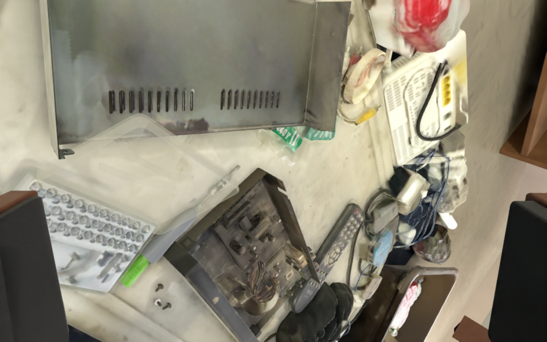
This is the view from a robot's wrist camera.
[request] Please give distance of the round cream ring near (366,70) from point (250,325). (Unit: cm)
[reply] about 37.9 centimetres
[request] The round cream ring near (366,70) — depth in cm?
[reply] about 48.1 centimetres
[request] I'd like the distance from the camera to point (304,105). (Unit: cm)
[reply] about 41.1 centimetres
